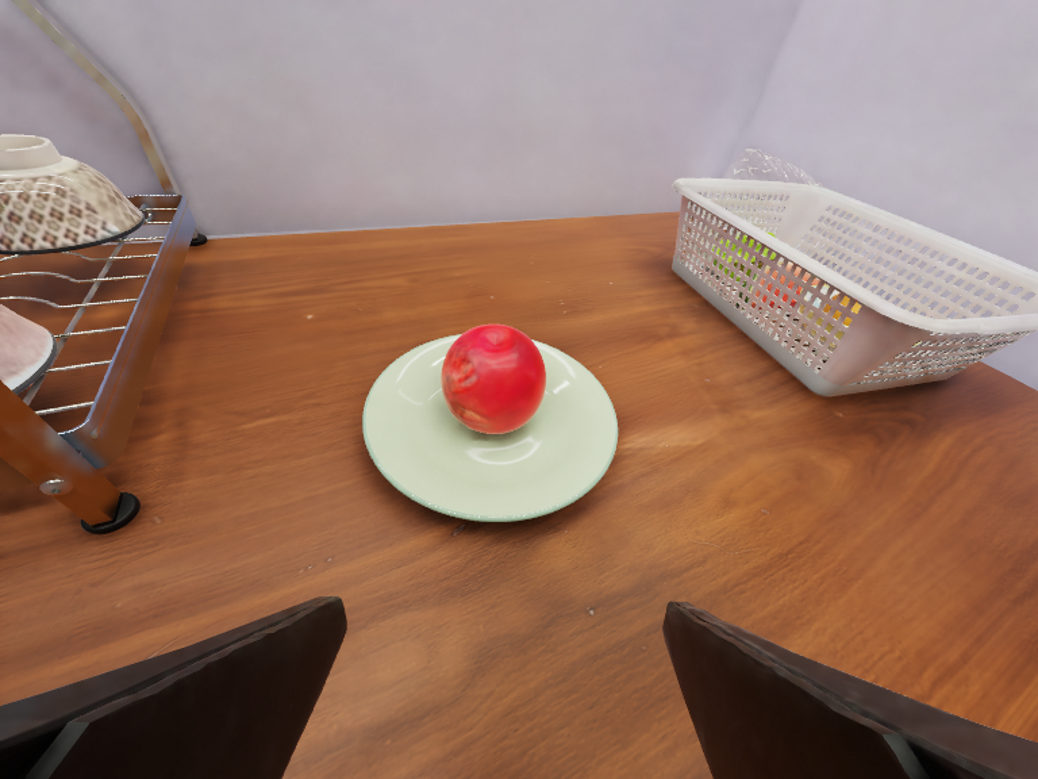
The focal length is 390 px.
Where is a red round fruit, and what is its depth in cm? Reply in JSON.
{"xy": [499, 379], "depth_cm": 24.5}
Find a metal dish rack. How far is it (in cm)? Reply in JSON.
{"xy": [62, 461], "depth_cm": 18.7}
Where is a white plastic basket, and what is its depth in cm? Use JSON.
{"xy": [892, 326], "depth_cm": 29.9}
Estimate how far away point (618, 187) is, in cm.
69.0
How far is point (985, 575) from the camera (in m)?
0.255
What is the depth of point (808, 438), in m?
0.332
